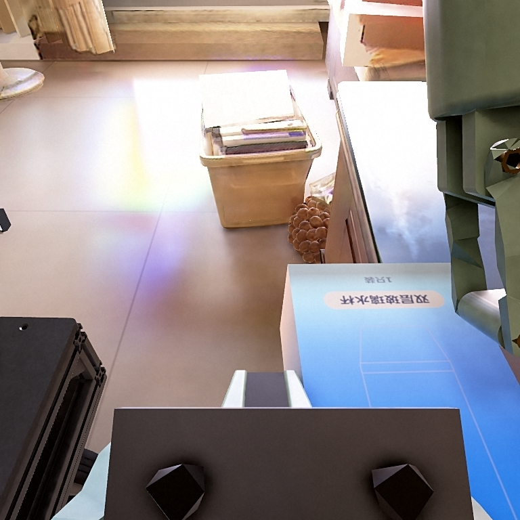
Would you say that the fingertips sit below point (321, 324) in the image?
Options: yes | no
yes
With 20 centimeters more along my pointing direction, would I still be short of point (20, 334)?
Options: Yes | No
Yes
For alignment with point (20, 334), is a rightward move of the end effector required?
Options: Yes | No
No
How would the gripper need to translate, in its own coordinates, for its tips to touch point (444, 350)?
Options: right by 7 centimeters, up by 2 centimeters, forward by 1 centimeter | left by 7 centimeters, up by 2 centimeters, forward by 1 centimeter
right by 7 centimeters, up by 2 centimeters, forward by 1 centimeter
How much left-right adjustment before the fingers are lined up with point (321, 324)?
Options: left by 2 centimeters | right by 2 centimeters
right by 2 centimeters
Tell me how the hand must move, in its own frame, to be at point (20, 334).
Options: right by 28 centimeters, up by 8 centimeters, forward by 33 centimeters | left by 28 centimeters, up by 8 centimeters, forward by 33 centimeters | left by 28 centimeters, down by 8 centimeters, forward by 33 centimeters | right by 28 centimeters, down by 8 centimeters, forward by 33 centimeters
left by 28 centimeters, down by 8 centimeters, forward by 33 centimeters
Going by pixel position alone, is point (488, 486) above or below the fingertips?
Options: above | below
below
